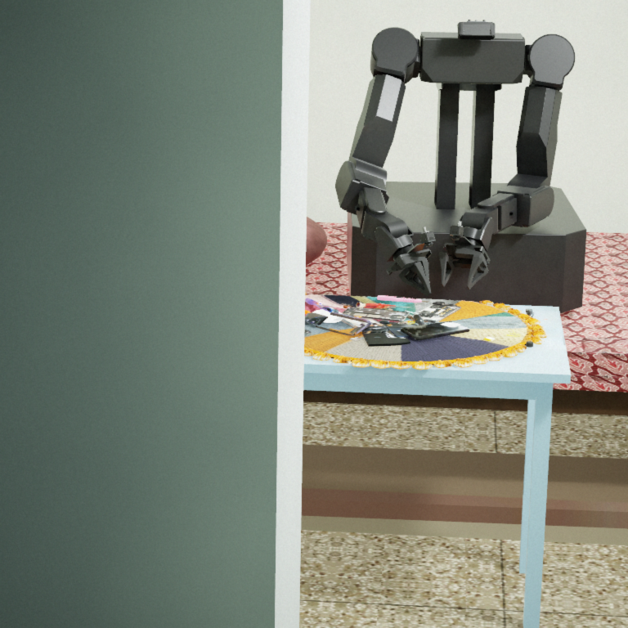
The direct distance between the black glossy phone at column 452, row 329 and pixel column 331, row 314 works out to 0.3 metres.
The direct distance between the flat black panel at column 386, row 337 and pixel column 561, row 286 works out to 0.8 metres.
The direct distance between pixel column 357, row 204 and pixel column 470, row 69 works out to 0.5 metres.
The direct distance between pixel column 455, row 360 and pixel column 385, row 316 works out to 0.3 metres.
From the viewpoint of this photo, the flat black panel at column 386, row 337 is 4.1 metres away.
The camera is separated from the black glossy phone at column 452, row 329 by 4.2 metres.
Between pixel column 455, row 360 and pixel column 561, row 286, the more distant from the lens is pixel column 561, row 286.
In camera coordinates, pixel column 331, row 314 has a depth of 4.3 metres.
